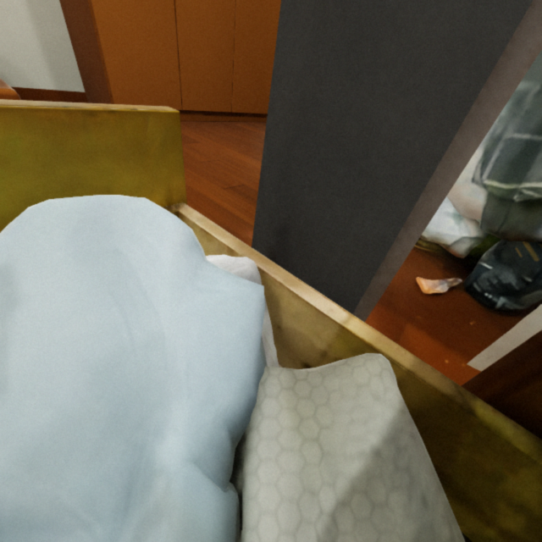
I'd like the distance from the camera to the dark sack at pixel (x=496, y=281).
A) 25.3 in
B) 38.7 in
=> A) 25.3 in
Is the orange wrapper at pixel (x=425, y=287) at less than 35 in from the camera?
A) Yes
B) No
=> A) Yes
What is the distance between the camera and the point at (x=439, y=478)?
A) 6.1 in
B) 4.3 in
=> B) 4.3 in
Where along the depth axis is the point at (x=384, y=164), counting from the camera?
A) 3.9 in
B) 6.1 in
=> B) 6.1 in
